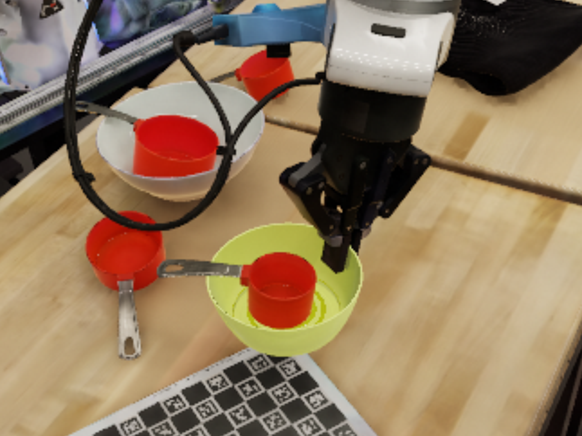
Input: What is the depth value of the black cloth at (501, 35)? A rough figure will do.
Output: 107 cm.
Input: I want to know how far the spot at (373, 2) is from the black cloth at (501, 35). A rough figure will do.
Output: 56 cm.
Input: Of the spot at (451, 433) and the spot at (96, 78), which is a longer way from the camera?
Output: The spot at (96, 78).
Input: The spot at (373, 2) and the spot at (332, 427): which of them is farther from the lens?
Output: The spot at (332, 427).
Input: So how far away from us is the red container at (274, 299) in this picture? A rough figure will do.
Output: 64 cm.
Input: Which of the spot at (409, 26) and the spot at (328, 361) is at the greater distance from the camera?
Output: The spot at (328, 361).
